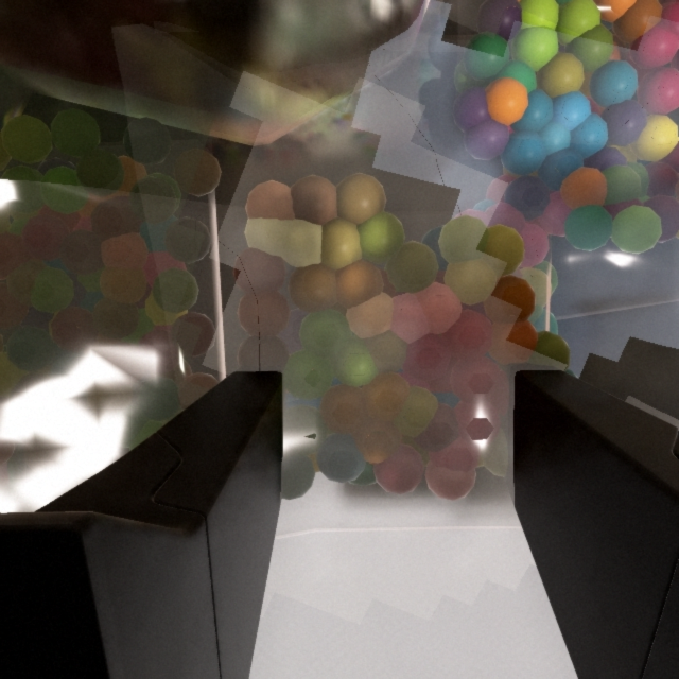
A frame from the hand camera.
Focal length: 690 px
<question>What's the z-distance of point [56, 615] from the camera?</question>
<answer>Estimated at 4 centimetres.</answer>
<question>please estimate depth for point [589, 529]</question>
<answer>8 centimetres or so.</answer>
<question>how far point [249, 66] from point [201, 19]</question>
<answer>They're about 1 centimetre apart.</answer>
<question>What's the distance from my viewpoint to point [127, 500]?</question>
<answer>The camera is 6 centimetres from point [127, 500].</answer>
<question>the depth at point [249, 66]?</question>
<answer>Approximately 10 centimetres.</answer>
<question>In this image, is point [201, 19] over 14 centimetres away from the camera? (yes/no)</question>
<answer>no</answer>
